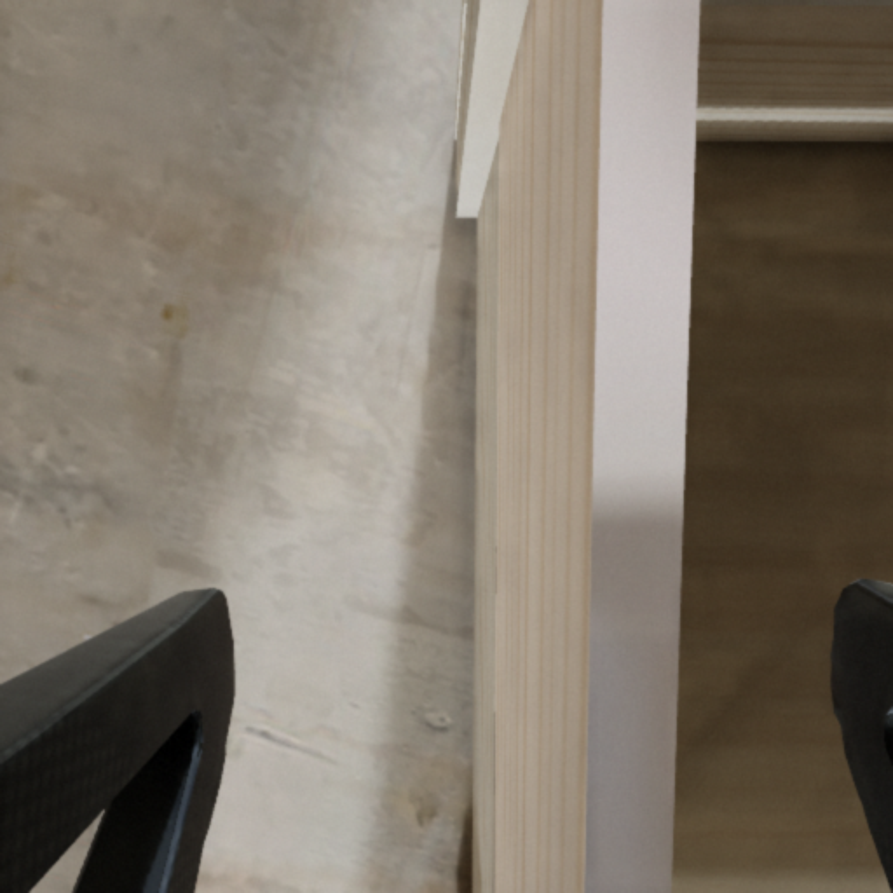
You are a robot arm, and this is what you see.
Question: Please say distance from gripper finger tip until the point at (803,625). I need it in millimetres.
Answer: About 228 mm from the point at (803,625).

Question: In the wrist camera image, does the gripper need to move up or down to point straight at the point at (166,98)?
Answer: Up, in its own frame.

Question: Please say distance from gripper finger tip until the point at (231,461). I need it in millimetres.
Answer: It's 210 mm.

Question: If the hand keeps moving straight where it points, how far until the fingertips are level with the point at (166,98)? I need it in millimetres.
Answer: That'd be 220 mm.

